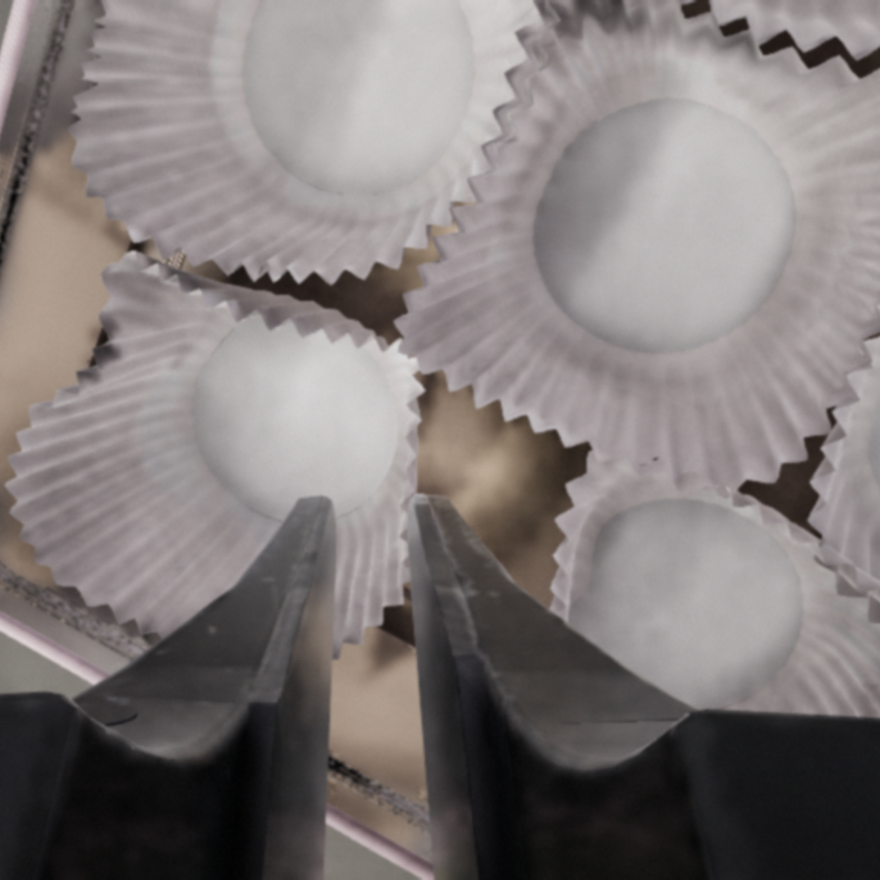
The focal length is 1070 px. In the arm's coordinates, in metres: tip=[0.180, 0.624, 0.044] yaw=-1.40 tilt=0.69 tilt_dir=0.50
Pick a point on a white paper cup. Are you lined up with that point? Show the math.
White paper cup: pixel (781, 159)
Going straight down, the gripper lands at: (414, 436)
Error right in the image: about 0.054 m
Error up in the image: about 0.043 m
Image right, in the arm's axes = (cos(yaw), sin(yaw)) = (cos(-1.40), sin(-1.40)) = (0.170, -0.985)
Image up, in the arm's axes = (-sin(yaw), cos(yaw)) = (0.985, 0.170)
Move = error right * image right + error up * image up = 0.054 * (0.170, -0.985) + 0.043 * (0.985, 0.170) = (0.052, -0.046) m
Target = tip + move = (0.180, 0.624) + (0.052, -0.046) = (0.232, 0.578) m
Length of the move = sqrt(0.052^2 + (-0.046)^2) = 0.069 m
Lined up (within 0.02 m)? 0.069 >= 0.02, so no
